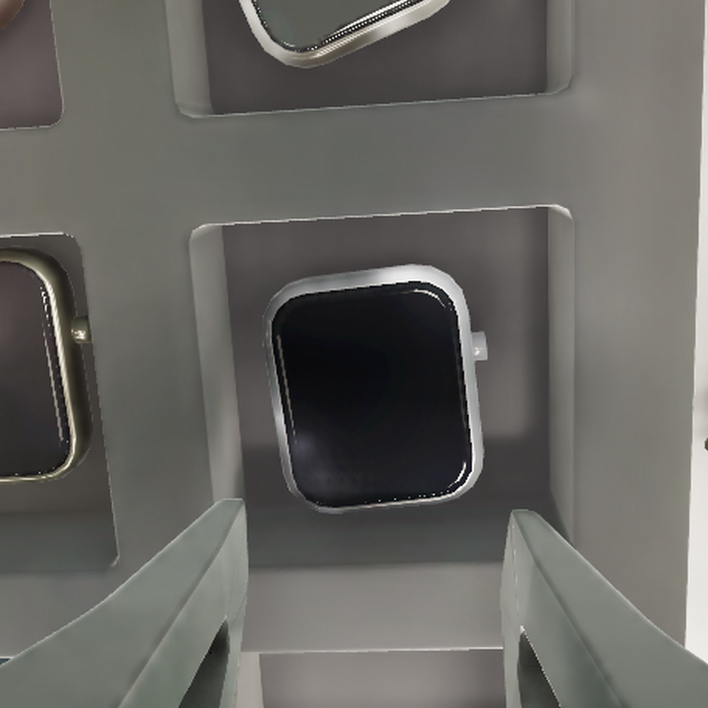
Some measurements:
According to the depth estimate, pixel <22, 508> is 18.6cm from the camera.
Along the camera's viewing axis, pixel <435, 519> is 17.2cm out.
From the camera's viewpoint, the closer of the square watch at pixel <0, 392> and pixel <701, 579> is the square watch at pixel <0, 392>.
